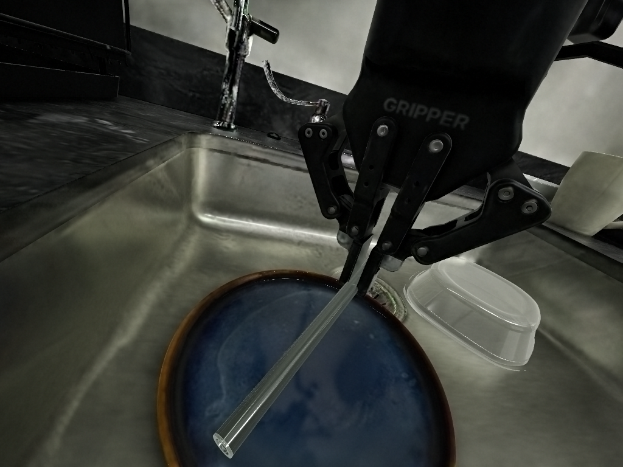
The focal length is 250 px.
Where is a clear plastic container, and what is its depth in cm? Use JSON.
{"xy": [468, 286], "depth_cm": 33.6}
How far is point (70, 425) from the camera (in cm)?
14.2
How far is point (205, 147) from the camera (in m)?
0.331
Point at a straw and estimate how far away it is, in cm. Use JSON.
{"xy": [250, 410], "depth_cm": 9.4}
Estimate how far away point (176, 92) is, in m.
0.411
